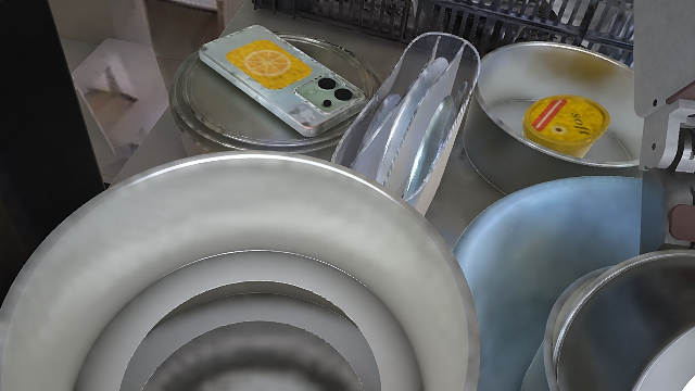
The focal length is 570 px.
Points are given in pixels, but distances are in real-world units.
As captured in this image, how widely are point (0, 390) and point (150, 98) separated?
4.931 ft

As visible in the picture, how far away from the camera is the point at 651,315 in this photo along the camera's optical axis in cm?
29.8

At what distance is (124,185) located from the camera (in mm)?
278

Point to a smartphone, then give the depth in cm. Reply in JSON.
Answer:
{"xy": [315, 90], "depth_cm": 51.8}

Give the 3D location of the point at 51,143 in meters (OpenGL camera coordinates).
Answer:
(-0.322, 0.056, -0.621)

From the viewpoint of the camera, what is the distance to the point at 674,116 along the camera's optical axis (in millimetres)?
358

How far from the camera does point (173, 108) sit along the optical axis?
1.697 ft

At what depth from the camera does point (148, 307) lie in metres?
0.318

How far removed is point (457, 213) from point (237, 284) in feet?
0.744

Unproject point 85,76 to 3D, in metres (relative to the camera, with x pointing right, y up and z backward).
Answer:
(-0.756, 0.343, -1.646)

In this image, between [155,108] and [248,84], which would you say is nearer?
[248,84]

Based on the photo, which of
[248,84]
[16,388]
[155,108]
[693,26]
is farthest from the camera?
[155,108]

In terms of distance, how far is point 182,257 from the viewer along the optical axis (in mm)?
335

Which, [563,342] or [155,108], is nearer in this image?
[563,342]

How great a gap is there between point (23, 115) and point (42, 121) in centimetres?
3.0

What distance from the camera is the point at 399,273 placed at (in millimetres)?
310

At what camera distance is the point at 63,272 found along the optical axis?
26.3cm

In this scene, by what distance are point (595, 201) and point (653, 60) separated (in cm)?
10.4
